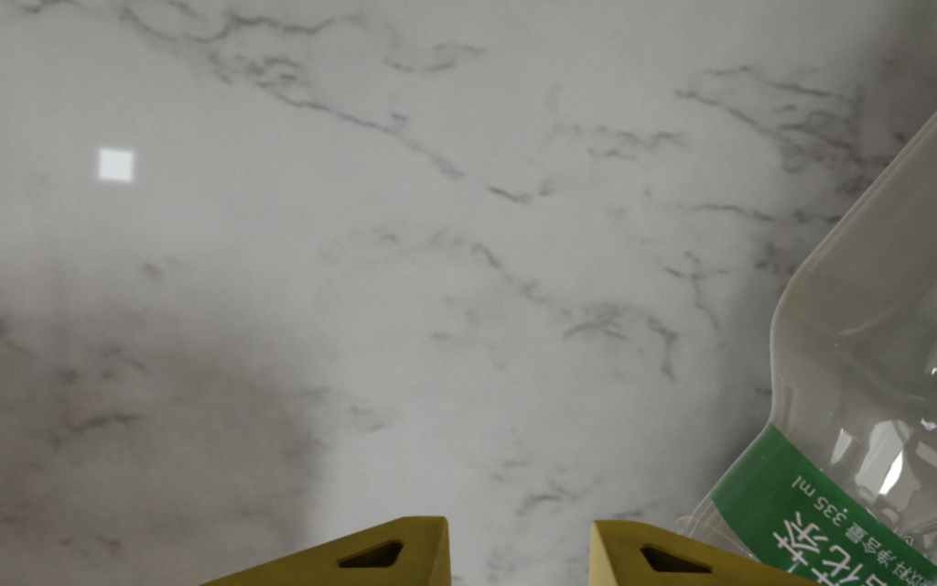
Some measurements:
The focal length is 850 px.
Is the gap between the fingertips and pixel <15, 144> smaller than 200 mm? yep
Do you know how far the fingertips are from pixel <9, 62>? That's about 146 mm.
Given the gripper's current pointing direction, how far ahead of the fingertips is pixel <505, 461>? Roughly 78 mm ahead of the tips.
